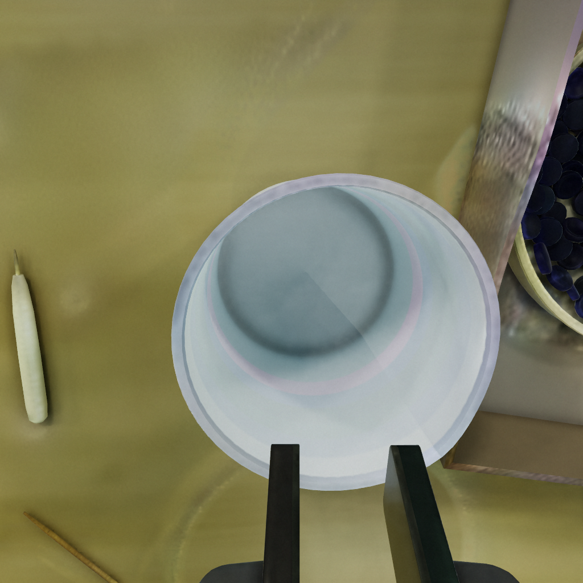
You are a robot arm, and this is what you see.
- Euclidean distance to the thin wooden stick from fingertips (m): 0.294
- the white plastic cup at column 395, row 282 depth along approach from the jaw tips (m): 0.184
- range to point column 464, row 331 from gripper tips (m): 0.104
- distance, fingertips to point column 272, row 413 (m): 0.116
- required lateral move for the white plastic cup: right
- Euclidean distance to point column 405, row 287 from fingertips (m): 0.179
